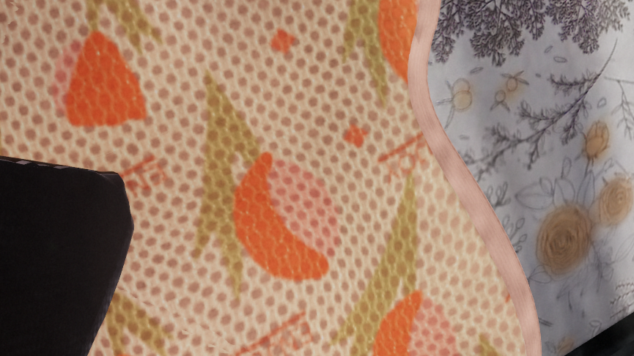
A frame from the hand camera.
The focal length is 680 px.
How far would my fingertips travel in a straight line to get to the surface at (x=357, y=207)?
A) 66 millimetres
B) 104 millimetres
A
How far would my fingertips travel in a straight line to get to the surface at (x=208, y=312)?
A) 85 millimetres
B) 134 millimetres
A
